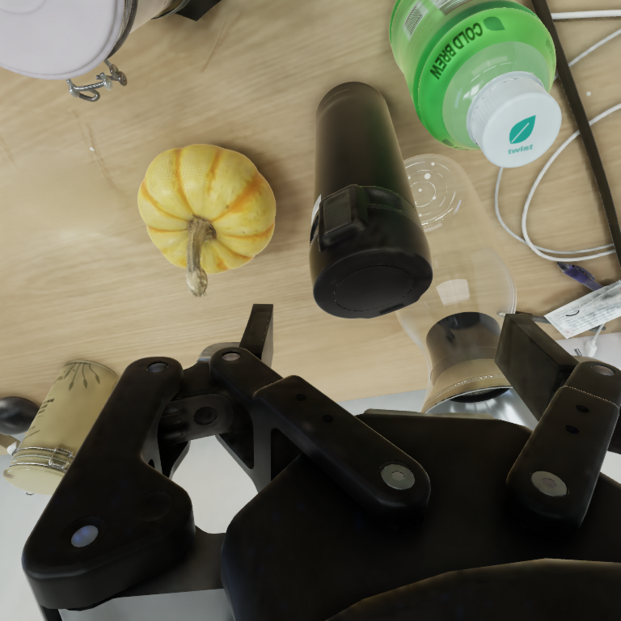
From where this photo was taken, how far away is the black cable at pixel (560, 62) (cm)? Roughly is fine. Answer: 32 centimetres
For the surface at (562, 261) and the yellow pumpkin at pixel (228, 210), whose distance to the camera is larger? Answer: the surface at (562, 261)
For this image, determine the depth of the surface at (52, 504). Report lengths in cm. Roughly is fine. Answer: 7 centimetres
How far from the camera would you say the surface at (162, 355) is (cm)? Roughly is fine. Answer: 61 centimetres
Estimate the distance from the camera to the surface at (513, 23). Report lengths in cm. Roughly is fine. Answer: 18 centimetres
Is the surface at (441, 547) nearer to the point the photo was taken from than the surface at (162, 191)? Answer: yes
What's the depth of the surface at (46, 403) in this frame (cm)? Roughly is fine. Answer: 57 centimetres
